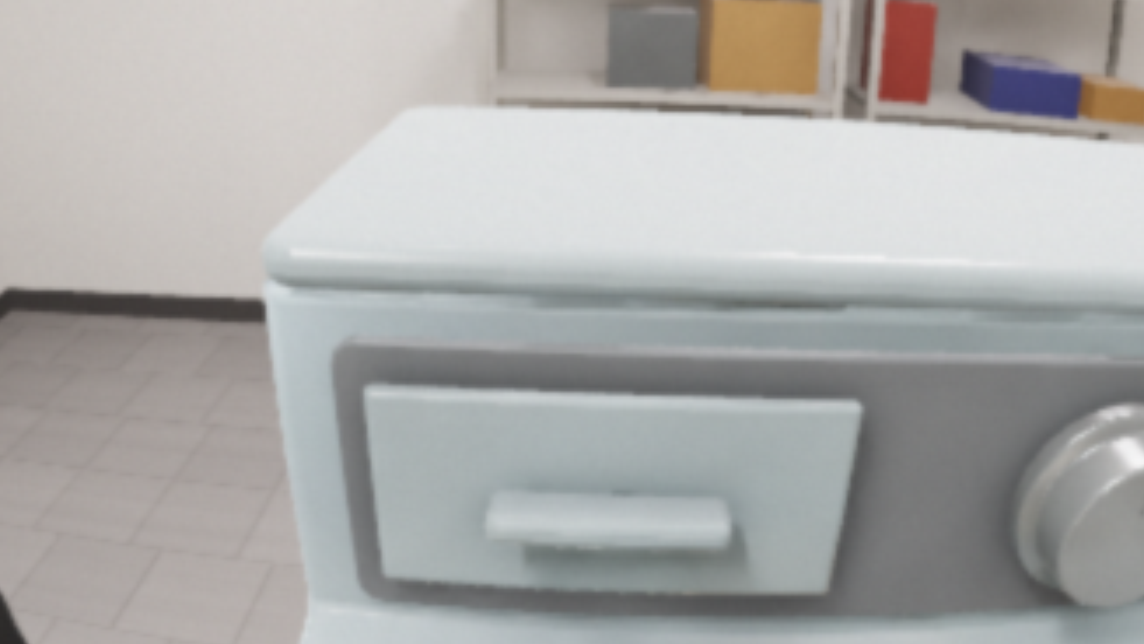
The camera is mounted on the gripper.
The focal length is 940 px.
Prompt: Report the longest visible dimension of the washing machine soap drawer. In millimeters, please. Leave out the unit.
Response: 99

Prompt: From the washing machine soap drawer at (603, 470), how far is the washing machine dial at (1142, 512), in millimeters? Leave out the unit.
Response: 117

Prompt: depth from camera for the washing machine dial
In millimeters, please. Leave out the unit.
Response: 170

